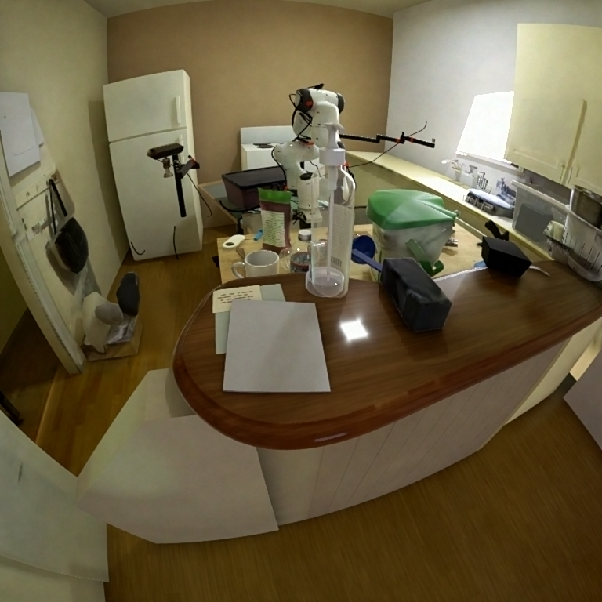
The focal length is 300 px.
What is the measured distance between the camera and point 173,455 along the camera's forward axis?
394 mm

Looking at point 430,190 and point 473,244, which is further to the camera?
point 430,190

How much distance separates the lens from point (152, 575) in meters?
0.724

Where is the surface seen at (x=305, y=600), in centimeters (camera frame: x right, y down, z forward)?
(1.6, 113.6, 71.8)

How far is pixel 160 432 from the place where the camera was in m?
0.349

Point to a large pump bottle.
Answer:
(334,233)

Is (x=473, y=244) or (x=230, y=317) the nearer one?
(x=230, y=317)

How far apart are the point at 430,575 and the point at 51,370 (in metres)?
2.480

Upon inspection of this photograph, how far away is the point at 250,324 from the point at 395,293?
0.228 meters

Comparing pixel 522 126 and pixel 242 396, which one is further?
pixel 522 126

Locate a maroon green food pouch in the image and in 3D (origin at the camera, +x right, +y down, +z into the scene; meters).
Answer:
(271,219), at (-0.088, -0.245, 0.863)

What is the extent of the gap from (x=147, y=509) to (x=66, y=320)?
4.949 feet

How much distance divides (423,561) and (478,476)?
0.516 meters

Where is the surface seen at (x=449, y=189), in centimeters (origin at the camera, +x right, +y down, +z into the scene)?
(105.8, -79.6, 183.1)

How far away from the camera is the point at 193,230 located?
8.528 ft

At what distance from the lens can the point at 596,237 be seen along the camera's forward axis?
0.488m

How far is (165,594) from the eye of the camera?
0.667 m

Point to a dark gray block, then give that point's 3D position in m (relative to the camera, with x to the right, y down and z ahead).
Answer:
(410, 297), at (0.156, -0.005, 0.405)

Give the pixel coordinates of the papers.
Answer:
(295, 349)

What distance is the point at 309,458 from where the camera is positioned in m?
0.559

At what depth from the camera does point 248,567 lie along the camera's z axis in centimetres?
82.2
